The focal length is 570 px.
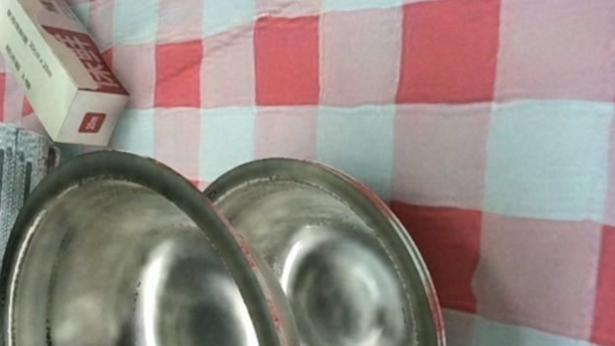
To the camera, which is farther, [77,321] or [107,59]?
[107,59]

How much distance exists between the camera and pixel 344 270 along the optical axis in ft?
0.82

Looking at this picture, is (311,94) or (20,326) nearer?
(20,326)

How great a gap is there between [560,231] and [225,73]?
18.1 cm

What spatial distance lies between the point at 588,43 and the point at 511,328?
10.3 centimetres

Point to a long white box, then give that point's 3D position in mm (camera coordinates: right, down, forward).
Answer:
(51,79), at (-153, -55, 337)

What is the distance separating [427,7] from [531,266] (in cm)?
10.8

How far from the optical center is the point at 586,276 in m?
0.19

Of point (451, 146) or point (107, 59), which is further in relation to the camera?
point (107, 59)

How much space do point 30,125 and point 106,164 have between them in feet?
0.98

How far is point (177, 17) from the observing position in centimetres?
32.3

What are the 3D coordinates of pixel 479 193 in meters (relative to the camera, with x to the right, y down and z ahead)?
(0.065, 0.008, 0.217)

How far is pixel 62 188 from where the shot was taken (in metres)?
0.18

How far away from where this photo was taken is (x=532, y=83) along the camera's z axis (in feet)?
0.68

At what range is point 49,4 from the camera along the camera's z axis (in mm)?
381

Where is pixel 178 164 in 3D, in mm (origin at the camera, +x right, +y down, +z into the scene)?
(-74, -5, 325)

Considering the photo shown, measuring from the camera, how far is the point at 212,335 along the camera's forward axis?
0.20 m

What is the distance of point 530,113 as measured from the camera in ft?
0.68
